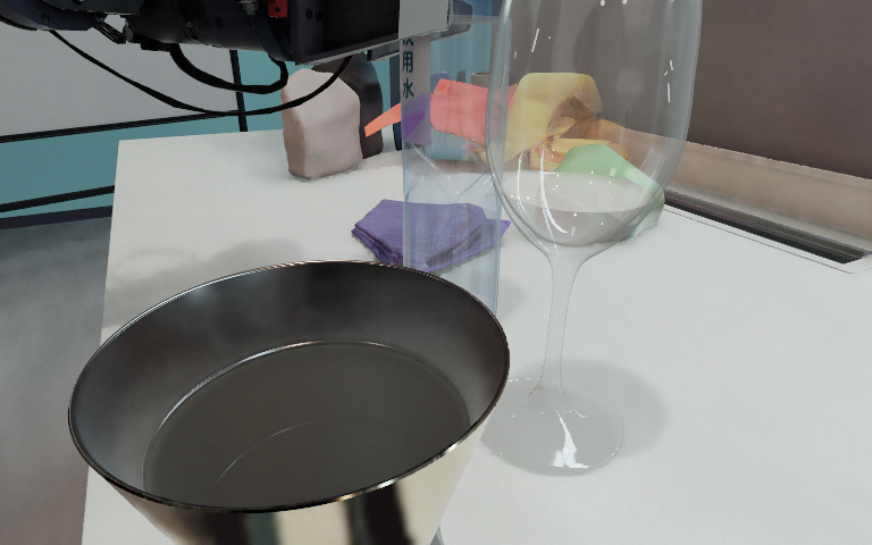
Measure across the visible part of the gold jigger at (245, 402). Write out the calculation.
Physical size ≈ 4.1 cm
Endpoints: (69, 402), (497, 402)
Size in pixels = 497 - 69 = 428 px
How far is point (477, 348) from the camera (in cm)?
6.5
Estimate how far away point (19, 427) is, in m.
1.370
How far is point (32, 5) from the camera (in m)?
0.265
